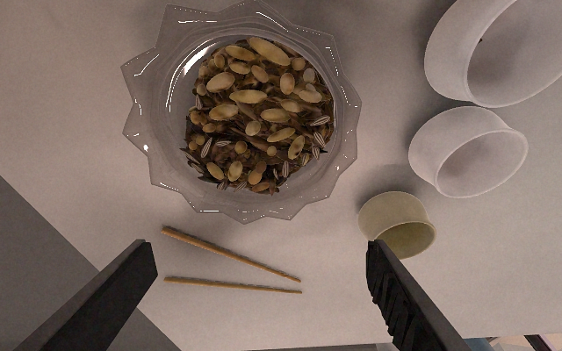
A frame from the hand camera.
> What's the sideways correction so the jaws line up with the clear bowl at x=171, y=70?
Approximately 0.077 m to the left.
> What's the sideways correction so the jaws line up with the white cup at x=473, y=157?
Approximately 0.204 m to the right.
> What's the sideways correction so the jaws line up with the spot at x=302, y=130?
Approximately 0.028 m to the right.
> What's the sideways correction so the jaws line up with the spot at x=395, y=129?
Approximately 0.124 m to the right.
